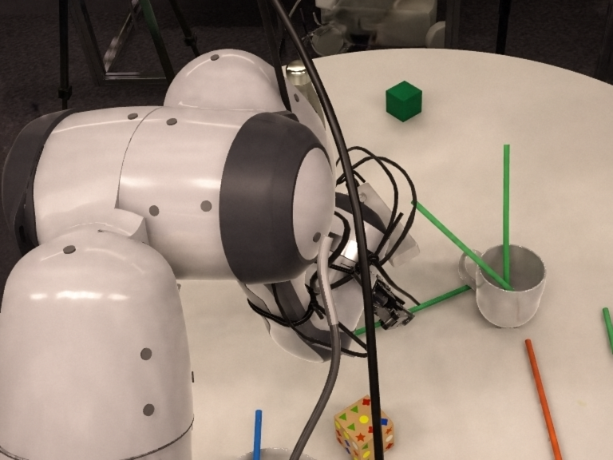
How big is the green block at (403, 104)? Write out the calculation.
Physical size ≈ 8.1 cm
Opposite edges: (403, 80), (403, 122)
Size in the image = 122 - 80 = 42 px
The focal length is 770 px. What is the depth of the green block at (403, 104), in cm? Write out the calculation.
Depth = focal length * physical size / size in the image = 770 * 8.1 / 42 = 148.5 cm
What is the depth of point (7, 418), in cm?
39.9
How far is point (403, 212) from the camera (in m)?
1.290
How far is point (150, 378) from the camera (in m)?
0.402
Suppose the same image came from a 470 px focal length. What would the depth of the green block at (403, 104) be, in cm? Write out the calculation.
Depth = focal length * physical size / size in the image = 470 * 8.1 / 42 = 90.6 cm
